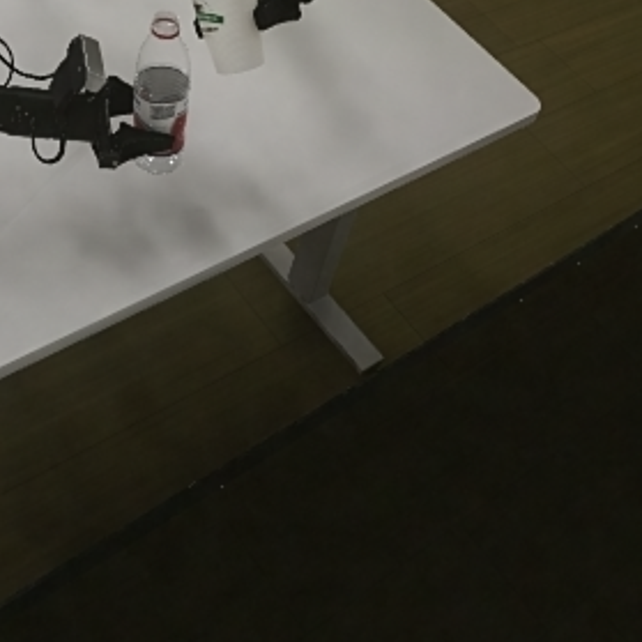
Kindly provide the distance between the white paper cup at pixel 231,8 and the spot at 383,429. Answer in m. Return JSON. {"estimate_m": 1.17}
The clear water bottle at pixel 150,104 from the spot at 323,17, distance? Answer in m. Return JSON. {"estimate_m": 0.55}
Is the spot at 383,429 nearer the camera than the white paper cup at pixel 231,8, or is it the reverse? Return JSON. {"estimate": "white paper cup at pixel 231,8"}
Measure the straight-line distance from the spot at 555,574 to the spot at 360,321. Answer in m. Return JSON. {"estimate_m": 0.65}
Estimate how far the spot at 316,5 lies from the spot at 60,617 in the physical scene. Answer in m. Return JSON. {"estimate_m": 1.09}
How far does the clear water bottle at pixel 150,104 lie from the point of view of this shot? Answer in m. Return JSON. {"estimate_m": 1.16}
i need the depth for the spot at 555,574
Answer in m. Return JSON. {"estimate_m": 1.98}
